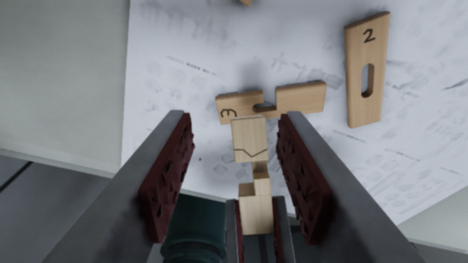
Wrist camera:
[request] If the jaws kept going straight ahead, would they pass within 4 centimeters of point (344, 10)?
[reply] nope
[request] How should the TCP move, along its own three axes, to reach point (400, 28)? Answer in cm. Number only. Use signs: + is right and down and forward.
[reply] [12.0, -3.5, 9.5]
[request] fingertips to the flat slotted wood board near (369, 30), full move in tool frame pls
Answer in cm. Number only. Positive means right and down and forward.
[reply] [9.2, -3.4, 8.6]
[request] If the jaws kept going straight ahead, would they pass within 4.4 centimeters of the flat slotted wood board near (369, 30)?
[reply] nope
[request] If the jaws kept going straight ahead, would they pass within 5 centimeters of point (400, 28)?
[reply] nope
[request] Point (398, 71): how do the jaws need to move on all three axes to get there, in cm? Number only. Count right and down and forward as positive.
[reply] [13.5, -0.3, 10.1]
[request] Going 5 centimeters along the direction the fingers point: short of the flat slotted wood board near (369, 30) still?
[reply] yep
